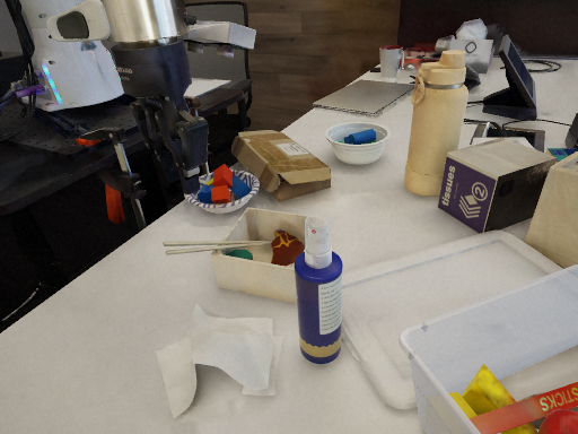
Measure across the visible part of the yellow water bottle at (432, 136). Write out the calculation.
True span ~ 20.8 cm
Endpoints: (422, 195), (443, 84)
Span in the image = sqrt((443 - 422)**2 + (195 - 84)**2) = 113 px
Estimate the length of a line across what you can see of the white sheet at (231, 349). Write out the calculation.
True span ~ 15.1 cm
Endpoints: (160, 366), (282, 338)
Span in the image = sqrt((282 - 160)**2 + (366 - 338)**2) = 125 px
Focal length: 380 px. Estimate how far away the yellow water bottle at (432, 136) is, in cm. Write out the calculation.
Distance from the camera = focal length * true span / span in the image = 380 * 20.8 / 113 = 69.9 cm
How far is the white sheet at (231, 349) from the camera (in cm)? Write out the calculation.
Distance from the camera = focal length * true span / span in the image = 380 * 15.1 / 125 = 45.9 cm
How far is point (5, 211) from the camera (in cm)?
53.7
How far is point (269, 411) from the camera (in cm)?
40.4
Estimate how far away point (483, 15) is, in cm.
168.5
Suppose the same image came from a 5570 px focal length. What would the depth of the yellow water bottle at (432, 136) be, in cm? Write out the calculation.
Distance from the camera = focal length * true span / span in the image = 5570 * 20.8 / 113 = 1025.3 cm
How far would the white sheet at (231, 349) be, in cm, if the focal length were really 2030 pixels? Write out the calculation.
Distance from the camera = focal length * true span / span in the image = 2030 * 15.1 / 125 = 245.2 cm
